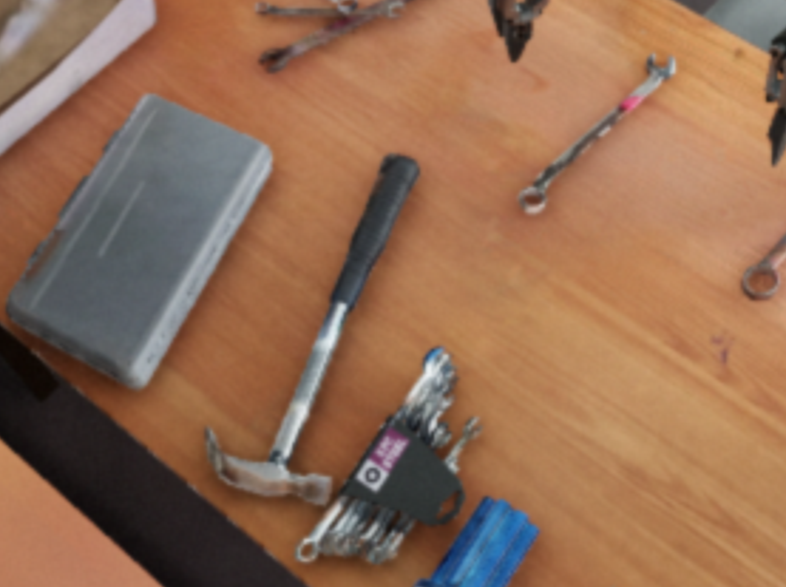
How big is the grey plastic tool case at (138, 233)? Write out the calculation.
Real size ≈ 23.3 cm
Endpoints: (68, 354), (206, 118)
Apparent size = √((206 − 68)² + (354 − 118)²) = 273 px
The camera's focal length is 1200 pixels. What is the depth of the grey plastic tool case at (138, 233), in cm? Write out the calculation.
Depth = focal length × real size ÷ apparent size = 1200 × 23.3 ÷ 273 = 102.4 cm
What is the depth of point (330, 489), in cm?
89.5
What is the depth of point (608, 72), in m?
1.038
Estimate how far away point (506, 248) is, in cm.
97.5
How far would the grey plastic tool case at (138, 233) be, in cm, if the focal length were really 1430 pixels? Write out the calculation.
Depth = focal length × real size ÷ apparent size = 1430 × 23.3 ÷ 273 = 122.0 cm
